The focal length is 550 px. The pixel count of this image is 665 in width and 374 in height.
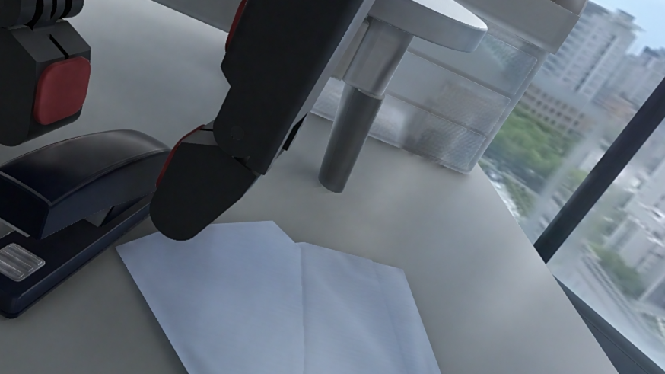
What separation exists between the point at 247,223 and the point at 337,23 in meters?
0.162

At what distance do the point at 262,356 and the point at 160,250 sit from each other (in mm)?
76

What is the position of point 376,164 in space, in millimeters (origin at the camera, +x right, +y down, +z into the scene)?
(41, -21, 510)

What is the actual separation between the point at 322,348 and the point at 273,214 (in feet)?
0.364

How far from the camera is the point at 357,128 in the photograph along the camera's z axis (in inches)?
15.55

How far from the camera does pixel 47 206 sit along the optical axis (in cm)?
19.8

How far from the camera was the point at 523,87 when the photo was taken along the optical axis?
55.0cm

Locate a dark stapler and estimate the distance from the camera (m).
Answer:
[75,187], 0.211 m

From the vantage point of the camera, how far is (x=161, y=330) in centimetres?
24.3

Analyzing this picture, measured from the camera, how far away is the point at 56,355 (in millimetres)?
211

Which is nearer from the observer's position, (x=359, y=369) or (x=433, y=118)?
(x=359, y=369)

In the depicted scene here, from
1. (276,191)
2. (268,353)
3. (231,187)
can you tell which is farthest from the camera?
(276,191)

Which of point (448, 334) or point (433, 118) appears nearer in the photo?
point (448, 334)

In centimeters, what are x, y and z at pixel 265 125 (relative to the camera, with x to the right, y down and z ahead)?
(-2.6, -2.4, 21.7)

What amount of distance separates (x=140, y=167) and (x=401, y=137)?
1.132 feet

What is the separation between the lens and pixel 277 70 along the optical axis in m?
0.207

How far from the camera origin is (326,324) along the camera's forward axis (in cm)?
29.2

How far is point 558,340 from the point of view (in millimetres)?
394
